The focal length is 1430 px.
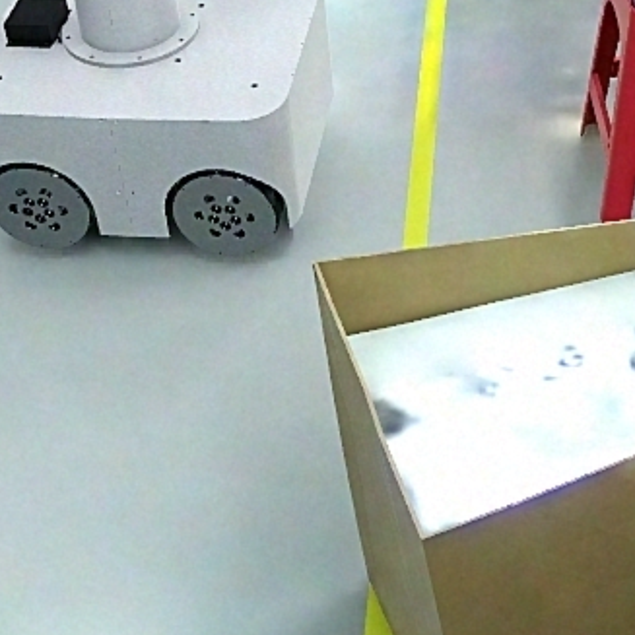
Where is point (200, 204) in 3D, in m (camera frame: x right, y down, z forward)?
(-0.206, -0.200, 2.546)

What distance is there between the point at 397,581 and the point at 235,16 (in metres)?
1.25

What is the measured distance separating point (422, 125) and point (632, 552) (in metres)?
1.52

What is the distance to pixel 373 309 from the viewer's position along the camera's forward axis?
173.7cm

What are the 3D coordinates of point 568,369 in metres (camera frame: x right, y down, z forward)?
(0.297, 0.063, 1.681)

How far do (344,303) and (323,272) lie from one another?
2.38 inches

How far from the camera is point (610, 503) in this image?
1461 millimetres

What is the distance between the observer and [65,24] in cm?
265.6

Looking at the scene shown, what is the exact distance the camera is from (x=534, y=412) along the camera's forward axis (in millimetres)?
1639

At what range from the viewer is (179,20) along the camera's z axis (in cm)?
261.8

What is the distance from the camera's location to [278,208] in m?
2.56

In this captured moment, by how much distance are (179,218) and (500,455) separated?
1.13 metres

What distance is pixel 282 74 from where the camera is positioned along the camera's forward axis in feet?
8.19

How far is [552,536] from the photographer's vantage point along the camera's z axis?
57.55 inches

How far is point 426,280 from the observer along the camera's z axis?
172.3 cm

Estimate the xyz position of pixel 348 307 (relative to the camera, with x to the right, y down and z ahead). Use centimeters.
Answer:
(3.8, -1.2, 172.5)
